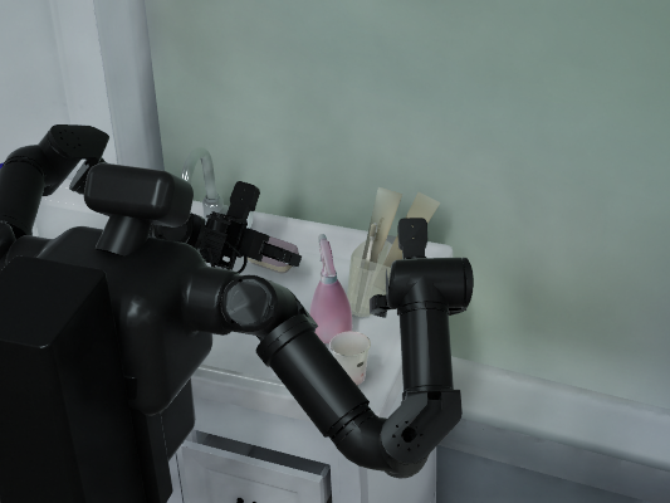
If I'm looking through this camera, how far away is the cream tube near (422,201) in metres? approximately 2.72 metres
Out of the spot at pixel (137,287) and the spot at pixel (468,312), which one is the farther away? the spot at pixel (468,312)
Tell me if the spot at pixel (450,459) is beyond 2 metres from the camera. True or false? true
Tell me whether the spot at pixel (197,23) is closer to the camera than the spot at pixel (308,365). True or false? false
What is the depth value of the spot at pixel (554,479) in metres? approximately 2.95 metres
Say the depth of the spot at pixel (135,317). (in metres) approximately 1.93 metres
